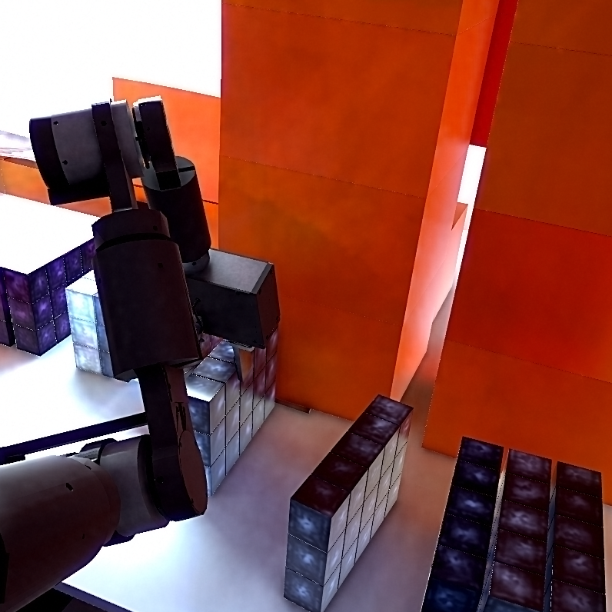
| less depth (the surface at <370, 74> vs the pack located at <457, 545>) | The pack located at <457, 545>. |
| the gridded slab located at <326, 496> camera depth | 61.5 cm. |
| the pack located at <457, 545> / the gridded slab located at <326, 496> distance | 12.4 cm. |
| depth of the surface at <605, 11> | 61.0 cm. |
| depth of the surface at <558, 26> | 63.0 cm. |
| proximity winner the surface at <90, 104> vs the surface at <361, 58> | The surface at <361, 58>. |
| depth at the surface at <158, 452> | 47.7 cm. |
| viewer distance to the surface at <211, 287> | 64.0 cm. |
